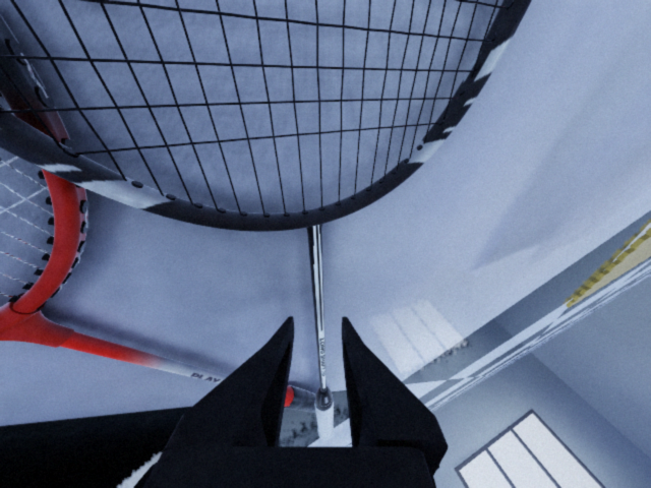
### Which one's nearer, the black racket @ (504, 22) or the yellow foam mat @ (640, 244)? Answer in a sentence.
I'd say the black racket.

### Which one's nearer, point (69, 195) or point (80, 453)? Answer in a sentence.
I'd say point (69, 195).

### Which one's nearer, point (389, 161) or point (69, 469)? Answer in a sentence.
I'd say point (389, 161).

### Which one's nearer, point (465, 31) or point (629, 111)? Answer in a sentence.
I'd say point (465, 31).

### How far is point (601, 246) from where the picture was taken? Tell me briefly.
19.0 in, roughly.

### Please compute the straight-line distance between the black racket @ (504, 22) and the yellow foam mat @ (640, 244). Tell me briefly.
Best guess: 41.9 in.

